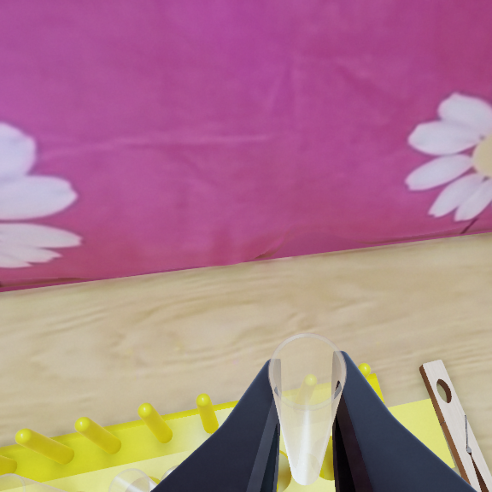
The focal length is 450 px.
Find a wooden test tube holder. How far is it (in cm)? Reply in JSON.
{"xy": [475, 471], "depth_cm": 32.1}
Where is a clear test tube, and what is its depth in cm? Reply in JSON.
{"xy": [297, 369], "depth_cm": 9.9}
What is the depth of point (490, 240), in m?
0.451
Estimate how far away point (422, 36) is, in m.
0.243
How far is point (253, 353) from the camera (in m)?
0.363
